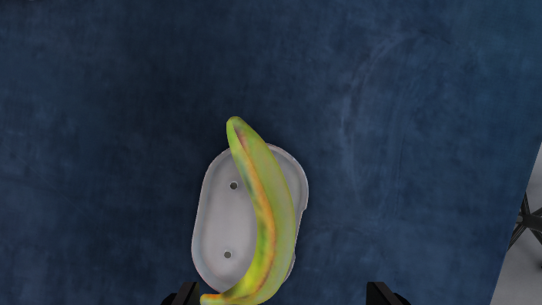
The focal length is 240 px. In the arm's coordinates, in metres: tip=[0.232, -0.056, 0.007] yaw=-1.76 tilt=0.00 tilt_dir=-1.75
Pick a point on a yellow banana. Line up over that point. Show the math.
Yellow banana: pixel (268, 179)
Spot straight below the gripper: (273, 228)
Offset right in the image ≈ -0.005 m
Offset up in the image ≈ 0.046 m
Image right, in the arm's axes = (cos(yaw), sin(yaw)) = (cos(-1.76), sin(-1.76)) = (-0.188, -0.982)
Image up, in the arm's axes = (-sin(yaw), cos(yaw)) = (0.982, -0.188)
Move = offset right × image right + offset up × image up = -0.005 × (-0.188, -0.982) + 0.046 × (0.982, -0.188) = (0.046, -0.004) m
New position = tip + move = (0.232, -0.056) + (0.046, -0.004) = (0.278, -0.060) m
Length of the move = √(0.046² + (-0.004)²) = 0.046 m
Already lined up (within 0.02 m)? 0.046 ≥ 0.02, so no
